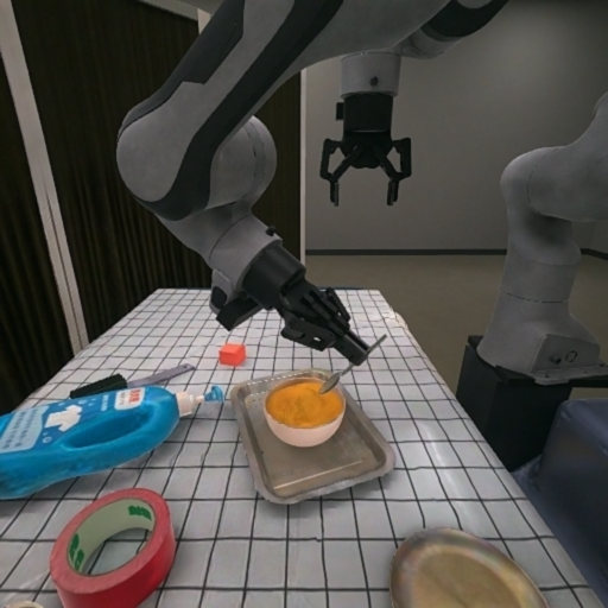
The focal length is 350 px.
Q1. Estimate the camera's range to pixel (369, 429).
a. 49 cm
b. 32 cm
A1. a

Q2. From the camera, how far is the orange cube near (230, 352)?
a. 136 cm
b. 563 cm
c. 277 cm
d. 67 cm
A2. d

Q3. Of the two, the blue pump bottle near (30, 463) and the red tape roll near (71, 548), which is closest to the camera?
a. the blue pump bottle
b. the red tape roll
A3. b

Q4. Depth check: which is nearer the camera, pixel (586, 188) or pixel (101, 601)?
a. pixel (101, 601)
b. pixel (586, 188)
A4. a

Q5. Looking at this photo, is pixel (284, 426) or pixel (424, 2) farther from where the picture was taken?
a. pixel (284, 426)
b. pixel (424, 2)
A5. a

Q6. Between the red tape roll near (71, 548) and the orange cube near (230, 352), what's the distance?
a. 54 cm
b. 38 cm
c. 108 cm
d. 76 cm
A6. b

Q7. If I'm looking through this camera, how far away is pixel (99, 257)?
a. 97 cm
b. 25 cm
c. 49 cm
A7. a

Q8. I want to know how far pixel (120, 272) is from the camera.
a. 102 cm
b. 168 cm
A8. a

